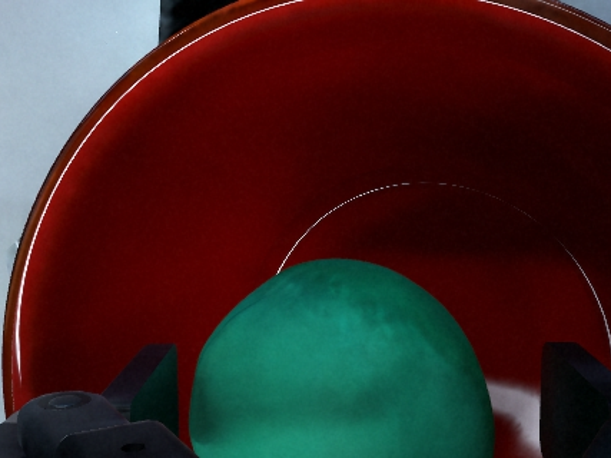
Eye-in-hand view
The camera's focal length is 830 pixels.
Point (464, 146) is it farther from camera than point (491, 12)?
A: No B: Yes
B
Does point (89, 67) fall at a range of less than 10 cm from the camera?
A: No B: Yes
A
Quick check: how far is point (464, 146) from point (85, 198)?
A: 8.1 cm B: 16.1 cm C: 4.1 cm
A
